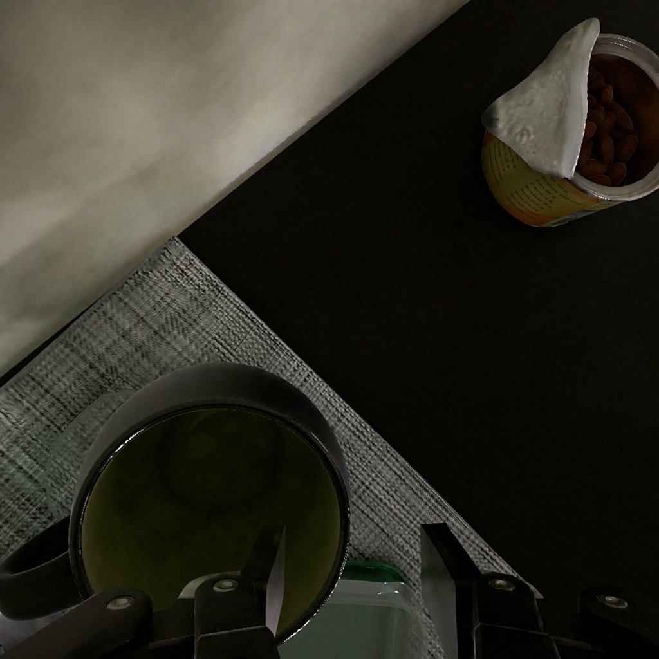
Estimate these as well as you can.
Give the fingertip-relative position of point (374, 100), gripper frame. Measure in cm. Round it.
Answer: Right 2 centimeters, up 21 centimeters, forward 13 centimeters.
How much more must the gripper move forward for its fingers to be level with the almond at (627, 143), in cm? Round it.
Answer: About 12 centimeters.
Tell me how to nudge the arm so it's aiming right at the opened food can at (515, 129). Measure in cm. Round it.
Answer: Right 9 centimeters, up 17 centimeters.
How far does the hand need to go straight ahead to be even with the opened food can, in cm? Round it.
Answer: About 9 centimeters.
how far do I still have to push forward to be even with point (551, 215)
Measure in cm. Round it.
Answer: About 13 centimeters.
How much further along its pointing direction must the tool tip go to reach the level of point (613, 499), in cm? Round it.
Answer: About 17 centimeters.
